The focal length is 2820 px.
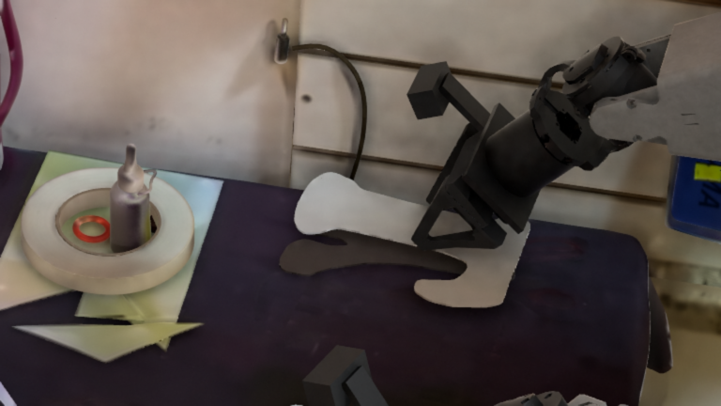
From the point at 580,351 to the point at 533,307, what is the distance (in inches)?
2.37

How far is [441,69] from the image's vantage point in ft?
7.26

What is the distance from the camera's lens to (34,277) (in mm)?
2242

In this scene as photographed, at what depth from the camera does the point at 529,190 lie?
2.22 metres

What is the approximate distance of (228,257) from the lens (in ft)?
7.48

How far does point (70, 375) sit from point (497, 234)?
0.35 meters

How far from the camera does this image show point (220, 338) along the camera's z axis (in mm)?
2206

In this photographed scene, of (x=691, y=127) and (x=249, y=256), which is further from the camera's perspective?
(x=249, y=256)

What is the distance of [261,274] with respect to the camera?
2266mm

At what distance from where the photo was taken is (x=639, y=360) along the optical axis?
2.22m

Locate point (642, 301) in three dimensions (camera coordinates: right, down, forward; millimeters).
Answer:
(227, 79, 2274)

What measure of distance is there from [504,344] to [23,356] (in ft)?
1.24

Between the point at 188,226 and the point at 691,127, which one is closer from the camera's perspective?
the point at 691,127

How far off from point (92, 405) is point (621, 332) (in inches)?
16.82

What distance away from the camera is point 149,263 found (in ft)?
7.33

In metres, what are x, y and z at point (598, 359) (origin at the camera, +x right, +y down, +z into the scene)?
(0.187, 0.123, 2.217)
